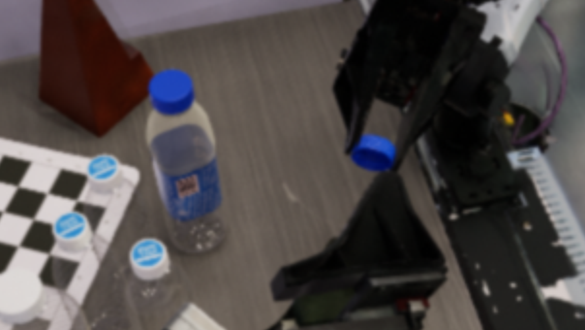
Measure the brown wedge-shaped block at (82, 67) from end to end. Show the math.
True size ~ 15.2 cm
Endpoints: (40, 14), (123, 117)
Size in the image = sqrt((123 - 40)**2 + (117 - 14)**2) = 132 px
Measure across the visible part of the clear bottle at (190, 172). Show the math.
True size ~ 5.9 cm
Endpoints: (157, 180), (216, 166)
Size in the image = sqrt((216 - 157)**2 + (180 - 166)**2) = 61 px
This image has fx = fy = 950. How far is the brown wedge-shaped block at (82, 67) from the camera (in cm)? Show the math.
Distance from the camera = focal length * true size / size in the image = 950 * 15.2 / 132 = 109.4 cm
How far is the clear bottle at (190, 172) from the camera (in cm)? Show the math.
Distance from the camera = focal length * true size / size in the image = 950 * 5.9 / 61 = 91.9 cm
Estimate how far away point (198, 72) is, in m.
1.165
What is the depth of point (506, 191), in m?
1.016
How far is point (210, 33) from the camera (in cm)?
120.2
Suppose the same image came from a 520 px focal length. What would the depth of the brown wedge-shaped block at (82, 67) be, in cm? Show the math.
Distance from the camera = focal length * true size / size in the image = 520 * 15.2 / 132 = 59.9 cm
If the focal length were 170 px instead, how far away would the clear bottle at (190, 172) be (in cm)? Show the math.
Distance from the camera = focal length * true size / size in the image = 170 * 5.9 / 61 = 16.4 cm
